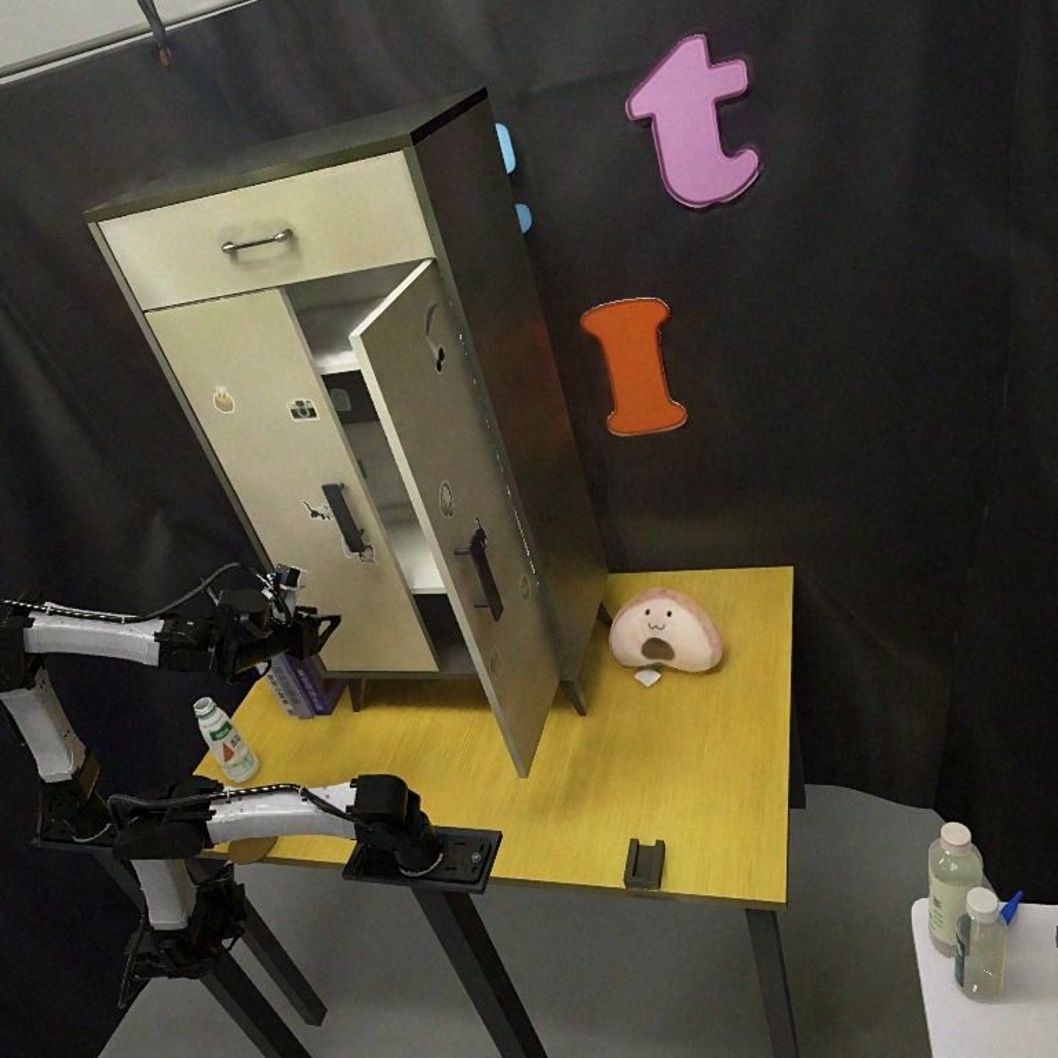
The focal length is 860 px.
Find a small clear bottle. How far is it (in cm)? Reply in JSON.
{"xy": [973, 960], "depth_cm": 101.8}
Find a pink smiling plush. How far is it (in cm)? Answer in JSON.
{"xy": [663, 631], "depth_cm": 164.8}
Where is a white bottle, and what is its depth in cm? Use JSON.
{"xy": [218, 733], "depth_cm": 168.1}
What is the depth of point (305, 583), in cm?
137.2
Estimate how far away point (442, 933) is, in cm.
132.4
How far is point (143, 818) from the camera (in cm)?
118.3
